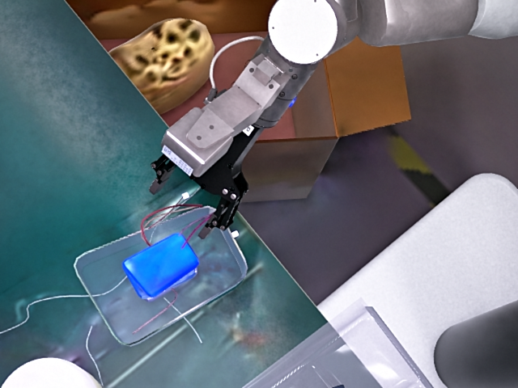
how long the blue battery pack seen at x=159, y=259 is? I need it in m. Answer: 0.074
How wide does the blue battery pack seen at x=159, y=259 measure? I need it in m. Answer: 0.050
